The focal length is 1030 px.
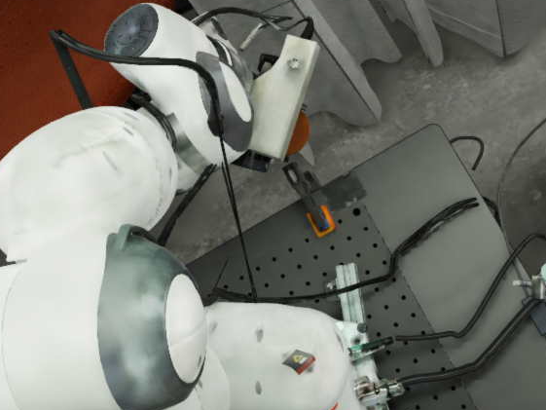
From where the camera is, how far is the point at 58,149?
695 millimetres

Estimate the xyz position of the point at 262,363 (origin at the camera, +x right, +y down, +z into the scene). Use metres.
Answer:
(-0.010, 0.142, 0.927)

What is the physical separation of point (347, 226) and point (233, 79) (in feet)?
1.250

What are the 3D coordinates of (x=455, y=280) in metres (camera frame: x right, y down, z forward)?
(0.232, 0.096, 1.315)

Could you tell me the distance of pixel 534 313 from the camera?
1271 millimetres

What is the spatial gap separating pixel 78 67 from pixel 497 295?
0.867 meters

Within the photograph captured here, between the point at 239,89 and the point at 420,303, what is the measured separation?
1.436 ft

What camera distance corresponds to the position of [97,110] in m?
0.782

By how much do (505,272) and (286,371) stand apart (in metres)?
0.459

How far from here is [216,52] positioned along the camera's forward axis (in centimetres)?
108.0

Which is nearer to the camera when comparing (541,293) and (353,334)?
(541,293)

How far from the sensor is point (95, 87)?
70.28 inches

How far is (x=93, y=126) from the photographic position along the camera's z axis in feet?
2.430

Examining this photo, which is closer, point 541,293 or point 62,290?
point 62,290

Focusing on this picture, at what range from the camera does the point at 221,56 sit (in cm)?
108.0

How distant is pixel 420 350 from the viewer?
130.1 centimetres

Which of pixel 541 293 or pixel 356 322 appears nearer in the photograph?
pixel 541 293
